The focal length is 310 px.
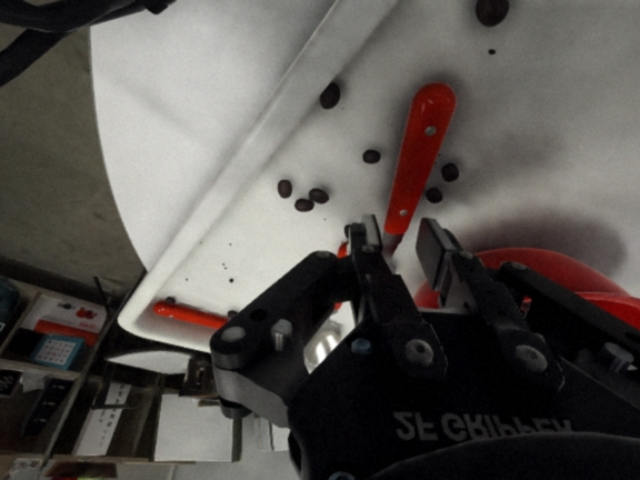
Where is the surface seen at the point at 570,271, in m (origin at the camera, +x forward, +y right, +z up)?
(0.158, 0.133, -0.017)

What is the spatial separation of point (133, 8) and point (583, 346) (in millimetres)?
166

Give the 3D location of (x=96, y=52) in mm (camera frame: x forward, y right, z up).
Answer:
(129, -88, 74)

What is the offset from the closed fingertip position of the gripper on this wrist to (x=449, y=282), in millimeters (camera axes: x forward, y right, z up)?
(-44, 12, -22)

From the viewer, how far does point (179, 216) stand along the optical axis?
0.205 metres

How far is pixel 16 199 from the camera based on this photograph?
128.7 centimetres

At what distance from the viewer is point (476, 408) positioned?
0.225ft

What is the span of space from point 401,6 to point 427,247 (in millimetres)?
99

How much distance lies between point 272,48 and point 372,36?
0.039 metres

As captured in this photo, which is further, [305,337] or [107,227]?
[107,227]

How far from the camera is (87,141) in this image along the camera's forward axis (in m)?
1.046

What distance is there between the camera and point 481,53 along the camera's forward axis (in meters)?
0.113

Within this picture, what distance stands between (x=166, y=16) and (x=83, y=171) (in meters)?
1.302

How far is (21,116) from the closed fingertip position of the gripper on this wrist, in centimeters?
129.3

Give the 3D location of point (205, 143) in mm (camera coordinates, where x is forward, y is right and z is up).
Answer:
(160, -57, 48)

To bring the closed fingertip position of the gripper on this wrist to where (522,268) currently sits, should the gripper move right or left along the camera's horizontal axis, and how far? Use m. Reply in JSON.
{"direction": "right", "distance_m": 0.037}

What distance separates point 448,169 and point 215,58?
0.114m

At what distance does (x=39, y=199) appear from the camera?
128.0cm

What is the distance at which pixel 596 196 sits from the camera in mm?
164

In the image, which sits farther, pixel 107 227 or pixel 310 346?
pixel 107 227

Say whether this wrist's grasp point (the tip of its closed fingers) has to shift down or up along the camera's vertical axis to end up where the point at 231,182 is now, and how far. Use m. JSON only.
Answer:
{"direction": "up", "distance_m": 0.021}

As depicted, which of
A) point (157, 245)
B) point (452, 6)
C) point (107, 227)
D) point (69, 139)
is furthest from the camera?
point (107, 227)

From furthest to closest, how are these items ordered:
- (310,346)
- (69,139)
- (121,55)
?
(69,139) → (310,346) → (121,55)

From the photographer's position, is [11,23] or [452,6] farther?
[452,6]

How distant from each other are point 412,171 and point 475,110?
3.6cm

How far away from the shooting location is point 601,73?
0.379ft

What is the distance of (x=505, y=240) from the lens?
0.650ft
